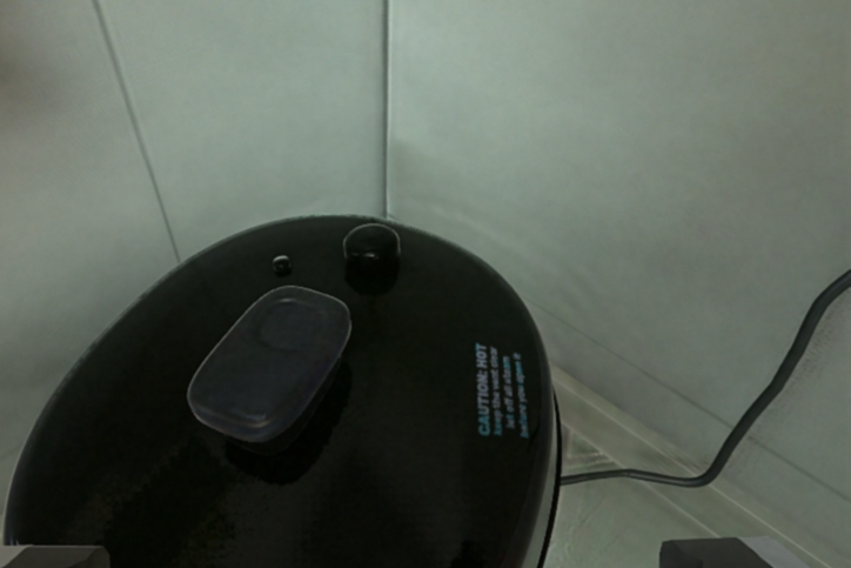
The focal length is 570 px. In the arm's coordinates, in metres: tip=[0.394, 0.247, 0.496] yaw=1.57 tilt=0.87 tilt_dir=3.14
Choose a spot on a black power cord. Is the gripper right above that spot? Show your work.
Black power cord: at (809, 325)
Spot straight below the gripper: below the image
Gap right in the image ~ 0.223 m
Gap up in the image ~ 0.165 m
Image right, in the arm's axes = (cos(yaw), sin(yaw)) = (cos(1.57), sin(1.57)) = (0.001, 1.000)
Image up, in the arm's axes = (-sin(yaw), cos(yaw)) = (-1.000, 0.001)
Move = gap right * image right + gap up * image up = 0.223 * (0.001, 1.000) + 0.165 * (-1.000, 0.001) = (-0.165, 0.223) m
Goal = tip + move = (0.394, 0.247) + (-0.165, 0.223) = (0.229, 0.470) m
Length of the move = sqrt((-0.165)**2 + 0.223**2) = 0.277 m
Lined up (within 0.02 m)? 0.277 >= 0.02, so no
